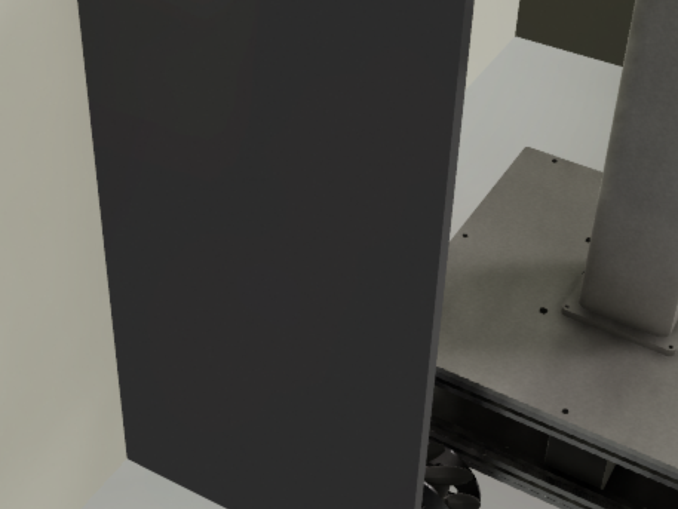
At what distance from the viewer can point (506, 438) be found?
74.77 inches

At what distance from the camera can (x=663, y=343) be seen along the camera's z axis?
5.926 feet

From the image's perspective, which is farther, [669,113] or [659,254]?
[659,254]

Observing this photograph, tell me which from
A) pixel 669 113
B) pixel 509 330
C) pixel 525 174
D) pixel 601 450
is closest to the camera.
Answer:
pixel 669 113

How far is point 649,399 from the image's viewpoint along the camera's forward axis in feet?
5.710

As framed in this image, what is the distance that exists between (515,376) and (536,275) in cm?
21.7

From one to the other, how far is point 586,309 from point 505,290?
0.412 ft

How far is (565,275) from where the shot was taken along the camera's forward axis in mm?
1929

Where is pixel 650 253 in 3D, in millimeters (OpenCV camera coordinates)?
(430, -2, 1735)

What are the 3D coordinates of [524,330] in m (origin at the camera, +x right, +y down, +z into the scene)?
(0.269, 0.109, 1.837)

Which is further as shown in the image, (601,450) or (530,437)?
(530,437)

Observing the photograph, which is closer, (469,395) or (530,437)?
(469,395)

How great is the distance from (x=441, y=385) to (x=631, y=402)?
263mm

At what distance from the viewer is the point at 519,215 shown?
2.035 m

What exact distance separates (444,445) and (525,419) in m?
0.151

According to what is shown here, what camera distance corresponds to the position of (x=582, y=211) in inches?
80.61

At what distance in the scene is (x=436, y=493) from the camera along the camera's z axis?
1795 millimetres

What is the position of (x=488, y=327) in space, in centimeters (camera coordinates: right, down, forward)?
(21.8, 10.5, 184.0)

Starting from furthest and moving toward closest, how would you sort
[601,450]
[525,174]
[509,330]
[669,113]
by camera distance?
[525,174]
[509,330]
[601,450]
[669,113]

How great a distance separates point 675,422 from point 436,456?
343 mm

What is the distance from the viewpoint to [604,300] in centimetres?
182.8

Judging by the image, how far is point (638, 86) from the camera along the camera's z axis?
159.2 centimetres

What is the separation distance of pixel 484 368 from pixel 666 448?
26.8 centimetres
